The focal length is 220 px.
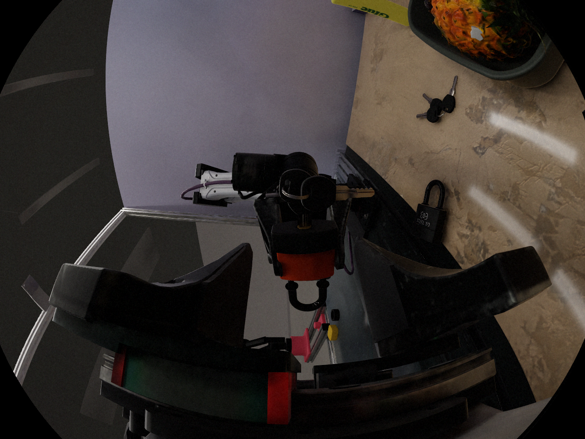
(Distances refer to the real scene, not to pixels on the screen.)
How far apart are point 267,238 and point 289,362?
0.221 metres

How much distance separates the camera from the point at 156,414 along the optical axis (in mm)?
18

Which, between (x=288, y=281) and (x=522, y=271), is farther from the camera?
(x=288, y=281)

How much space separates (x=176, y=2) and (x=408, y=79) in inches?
31.08

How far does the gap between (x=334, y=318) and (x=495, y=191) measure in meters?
0.585

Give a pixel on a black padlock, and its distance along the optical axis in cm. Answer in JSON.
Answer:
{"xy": [433, 218], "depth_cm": 25.9}

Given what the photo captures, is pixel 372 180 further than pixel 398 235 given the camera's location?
Yes

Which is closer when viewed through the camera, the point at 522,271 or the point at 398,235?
the point at 522,271

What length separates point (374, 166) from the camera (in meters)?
0.500

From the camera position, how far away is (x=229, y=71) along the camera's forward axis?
592 mm

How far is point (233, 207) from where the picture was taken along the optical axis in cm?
88.3

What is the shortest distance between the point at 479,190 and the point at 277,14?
745 mm

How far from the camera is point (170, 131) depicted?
68.5cm

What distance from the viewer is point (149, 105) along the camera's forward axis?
24.25 inches

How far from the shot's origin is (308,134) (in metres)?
0.736

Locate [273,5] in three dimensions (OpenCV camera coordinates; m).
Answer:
(-0.060, -0.693, 0.469)

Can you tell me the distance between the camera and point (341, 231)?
172mm

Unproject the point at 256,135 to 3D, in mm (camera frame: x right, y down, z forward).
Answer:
(-126, -297, 726)
